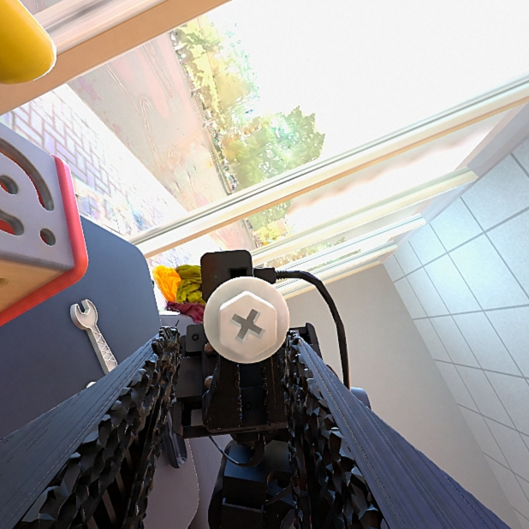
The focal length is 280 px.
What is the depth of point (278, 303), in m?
0.111
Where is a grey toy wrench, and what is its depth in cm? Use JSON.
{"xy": [90, 317], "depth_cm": 47.2}
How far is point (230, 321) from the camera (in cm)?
10.3
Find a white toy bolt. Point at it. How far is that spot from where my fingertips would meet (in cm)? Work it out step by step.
Where the fingertips would meet: at (231, 345), depth ≈ 9.7 cm
White toy bolt: at (242, 302), depth ≈ 10.2 cm
Ahead = object depth - fingertip depth = 10.2 - 9.7 = 0.5 cm
Right of the fingertips ≈ 0.4 cm
Down from the fingertips ≈ -1.4 cm
Straight-line distance = √(ahead² + right² + down²) = √(0.5² + 0.4² + (-1.4)²) = 1.5 cm
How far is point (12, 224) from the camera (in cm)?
21.8
